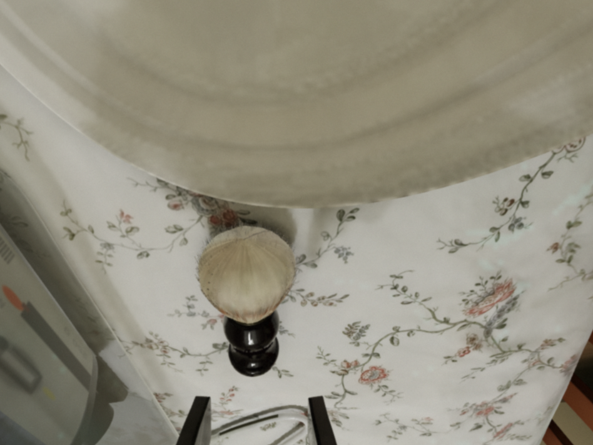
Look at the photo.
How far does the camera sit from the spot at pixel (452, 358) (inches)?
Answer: About 8.5in.
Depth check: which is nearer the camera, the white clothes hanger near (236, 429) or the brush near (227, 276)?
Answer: The brush.
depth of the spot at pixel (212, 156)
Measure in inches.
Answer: About 3.4in.
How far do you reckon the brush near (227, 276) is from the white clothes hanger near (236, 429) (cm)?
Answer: About 27.0cm.
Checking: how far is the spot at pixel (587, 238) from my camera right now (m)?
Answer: About 0.190m.
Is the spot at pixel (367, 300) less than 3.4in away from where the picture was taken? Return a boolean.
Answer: False
